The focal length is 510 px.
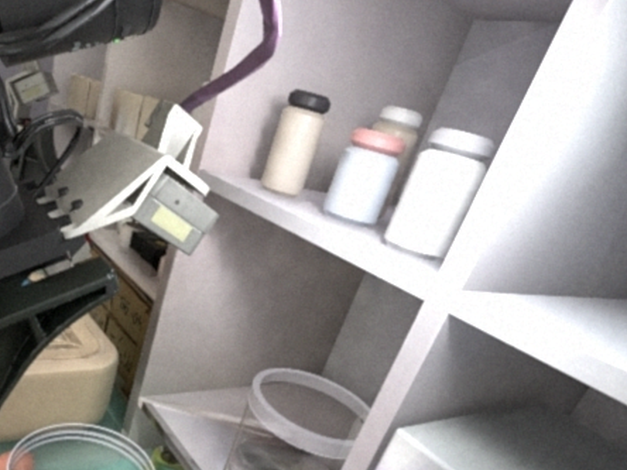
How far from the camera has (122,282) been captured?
0.617m

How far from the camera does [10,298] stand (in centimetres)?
17.8

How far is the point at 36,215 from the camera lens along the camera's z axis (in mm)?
191

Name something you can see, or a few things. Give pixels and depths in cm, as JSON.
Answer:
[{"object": "bottle", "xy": [372, 160], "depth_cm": 34.0}]

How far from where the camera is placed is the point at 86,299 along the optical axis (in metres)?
0.192

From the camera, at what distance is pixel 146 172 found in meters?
0.198

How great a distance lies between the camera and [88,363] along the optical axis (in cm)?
42.7

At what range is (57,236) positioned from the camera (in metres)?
0.179

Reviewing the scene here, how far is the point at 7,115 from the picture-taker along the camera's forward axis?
0.565 ft
